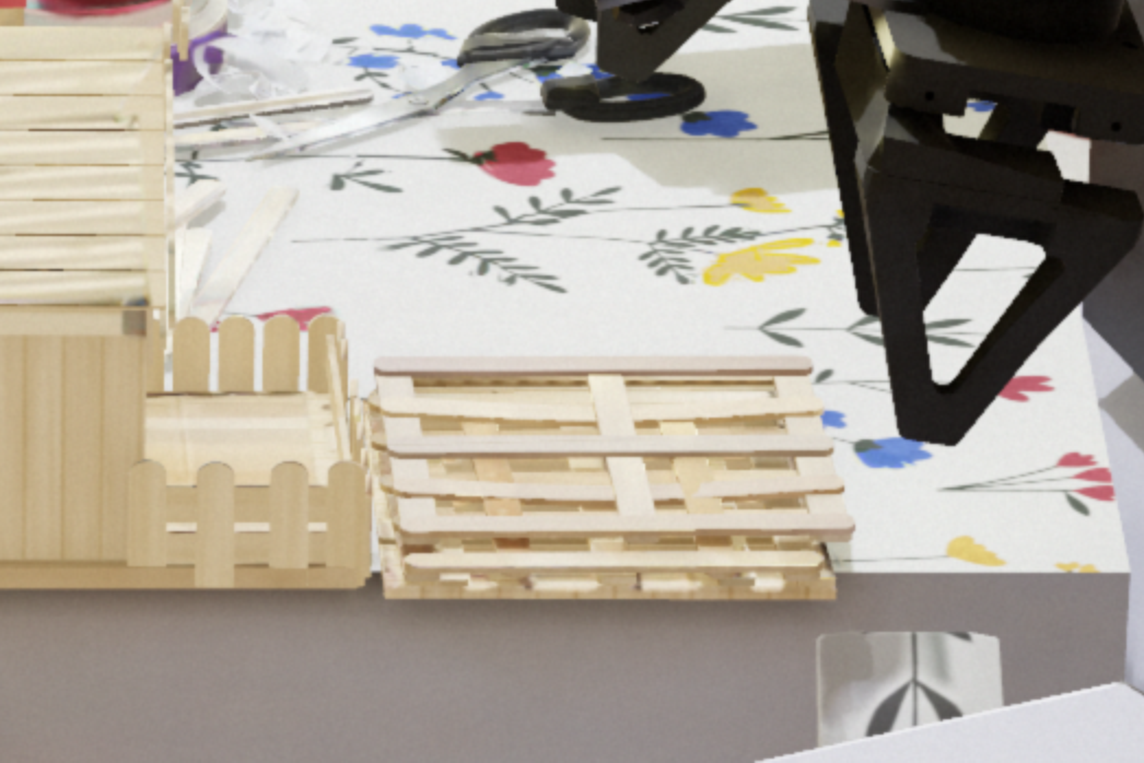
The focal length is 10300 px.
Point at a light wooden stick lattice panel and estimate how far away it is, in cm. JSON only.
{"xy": [622, 418], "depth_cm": 263.8}
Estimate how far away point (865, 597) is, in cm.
258.9
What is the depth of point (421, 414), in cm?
263.9
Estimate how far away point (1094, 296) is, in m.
3.146
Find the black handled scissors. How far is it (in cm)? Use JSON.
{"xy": [482, 53], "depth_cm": 290.9}
